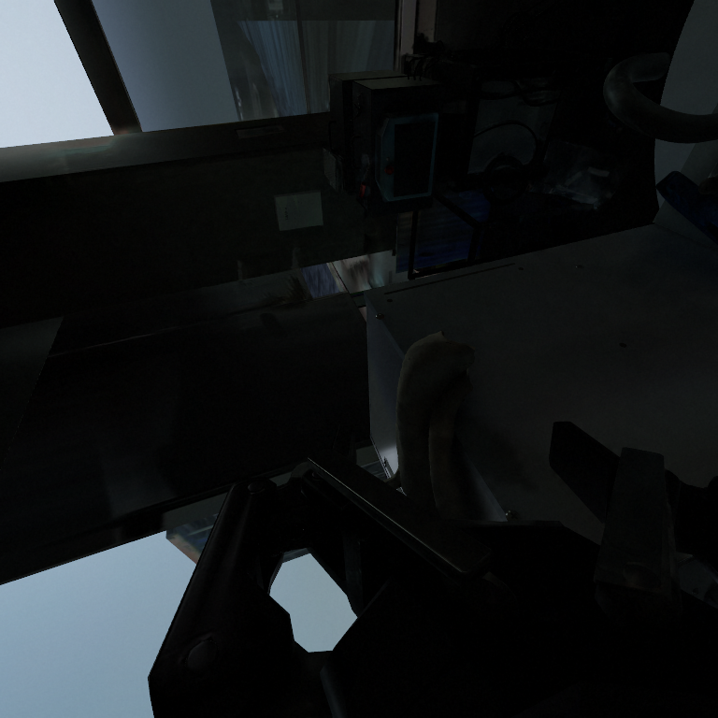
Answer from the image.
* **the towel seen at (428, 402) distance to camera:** 24.0 cm.
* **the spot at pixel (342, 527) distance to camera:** 9.1 cm.
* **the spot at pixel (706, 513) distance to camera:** 9.7 cm.
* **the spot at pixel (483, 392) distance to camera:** 25.4 cm.
